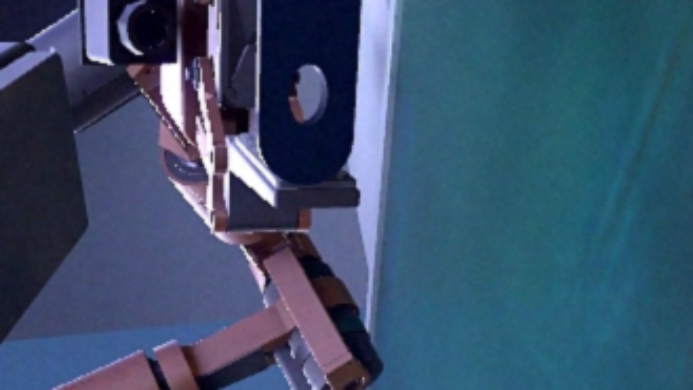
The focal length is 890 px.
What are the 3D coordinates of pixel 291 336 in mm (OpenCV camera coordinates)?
(-44, 114, 722)

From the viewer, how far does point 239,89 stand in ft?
0.984

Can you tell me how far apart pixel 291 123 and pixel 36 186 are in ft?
0.409

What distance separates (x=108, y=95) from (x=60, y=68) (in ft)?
1.387

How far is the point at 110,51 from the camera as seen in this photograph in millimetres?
298

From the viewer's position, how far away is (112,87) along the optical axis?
19.79 inches

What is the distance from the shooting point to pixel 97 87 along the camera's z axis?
49.8 centimetres

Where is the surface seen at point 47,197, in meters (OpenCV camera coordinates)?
(-0.030, 0.000, 0.092)

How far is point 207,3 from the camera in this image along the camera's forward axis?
306mm

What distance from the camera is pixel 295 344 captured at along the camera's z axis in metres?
0.713

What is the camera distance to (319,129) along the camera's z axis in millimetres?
214

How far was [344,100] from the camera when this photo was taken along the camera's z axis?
214mm

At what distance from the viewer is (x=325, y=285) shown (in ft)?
2.382

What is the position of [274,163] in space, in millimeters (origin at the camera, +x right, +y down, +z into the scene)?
(-17, -7, 213)
